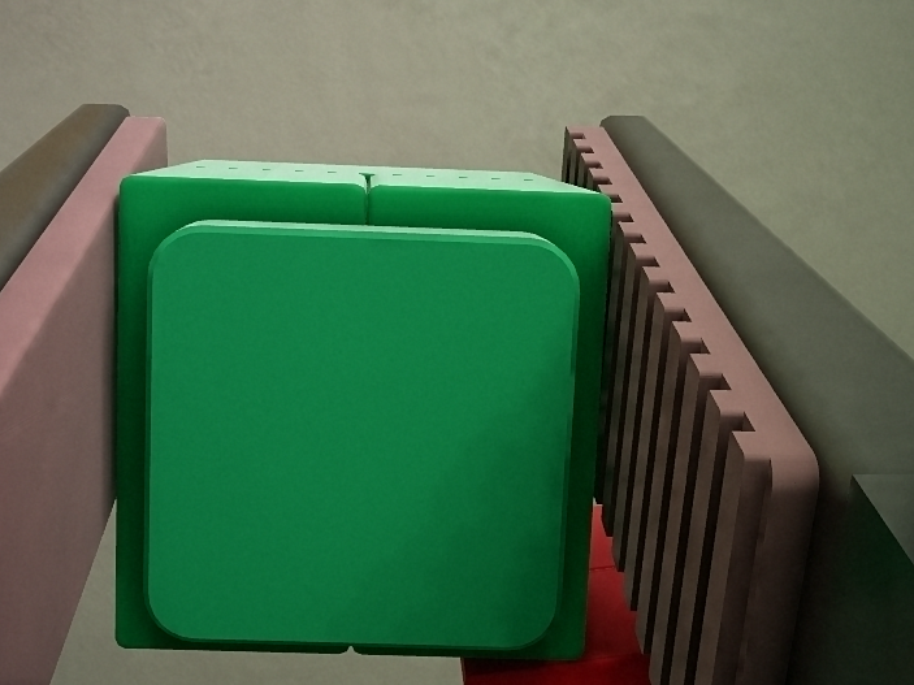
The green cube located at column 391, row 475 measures 3.2 centimetres across.
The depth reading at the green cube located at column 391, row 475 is 8.1 centimetres.
